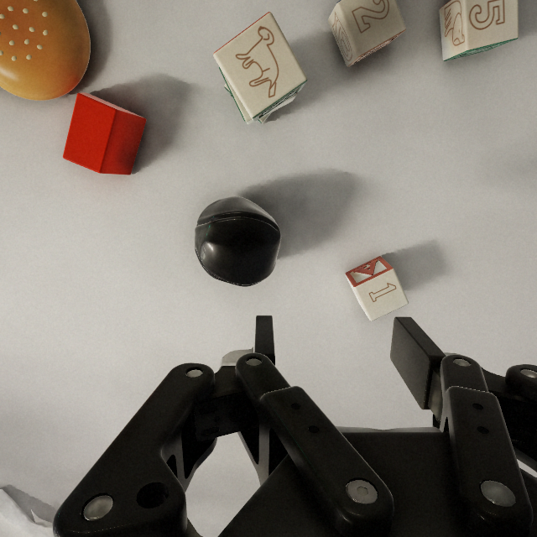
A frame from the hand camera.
How wide does the cube at x=388, y=291 measure in m?
Answer:
0.03 meters
teleop here, will the red block at x=97, y=128 fit between the pads at 0.096 meters open? Yes or no?
Answer:
yes
please estimate depth for the cube at x=388, y=291
Measure in m.
Answer:
0.26 meters
In the actual world, the red block at x=97, y=128 is how far from the cube at x=388, y=291 in m?
Answer:
0.21 meters
